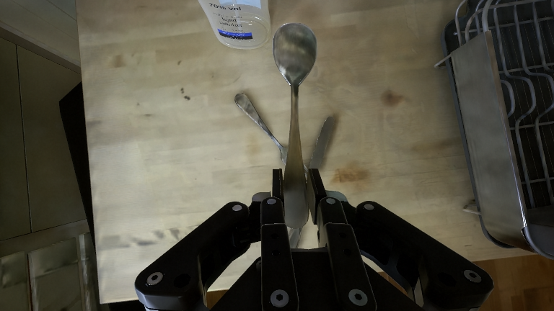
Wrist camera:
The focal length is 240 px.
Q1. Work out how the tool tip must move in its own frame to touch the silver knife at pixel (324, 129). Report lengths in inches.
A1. 3 inches to the right, then 2 inches down, then 10 inches forward.

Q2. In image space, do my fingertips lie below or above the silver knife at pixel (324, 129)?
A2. Below.

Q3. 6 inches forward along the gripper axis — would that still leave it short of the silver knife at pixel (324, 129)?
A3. Yes.

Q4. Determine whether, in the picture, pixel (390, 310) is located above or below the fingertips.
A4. Below.

